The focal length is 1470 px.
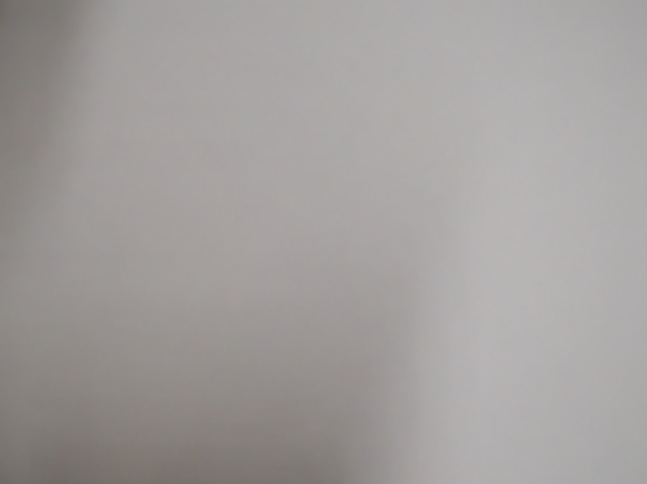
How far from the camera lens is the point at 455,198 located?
105mm

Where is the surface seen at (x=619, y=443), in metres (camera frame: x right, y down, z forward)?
(0.023, 0.015, 0.112)

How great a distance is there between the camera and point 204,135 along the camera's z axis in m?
0.103

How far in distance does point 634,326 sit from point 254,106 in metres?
0.033

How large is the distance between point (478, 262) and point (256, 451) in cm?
2.2

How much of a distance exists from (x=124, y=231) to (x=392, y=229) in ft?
0.063

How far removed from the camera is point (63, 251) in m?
0.104

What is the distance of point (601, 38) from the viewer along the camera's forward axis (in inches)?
4.03

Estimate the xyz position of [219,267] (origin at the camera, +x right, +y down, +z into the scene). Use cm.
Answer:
(-0.7, 0.2, 10.6)

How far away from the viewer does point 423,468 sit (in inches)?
4.38

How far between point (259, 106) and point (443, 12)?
0.046 ft

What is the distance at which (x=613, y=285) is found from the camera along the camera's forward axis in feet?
0.353

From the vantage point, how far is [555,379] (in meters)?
0.110

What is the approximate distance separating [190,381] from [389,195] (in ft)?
0.066

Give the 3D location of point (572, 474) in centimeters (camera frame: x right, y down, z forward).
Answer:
(1.9, 1.8, 11.2)

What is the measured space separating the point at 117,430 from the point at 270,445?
1.1 cm

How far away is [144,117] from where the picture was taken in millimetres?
102

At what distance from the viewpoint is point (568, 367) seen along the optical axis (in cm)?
10.9
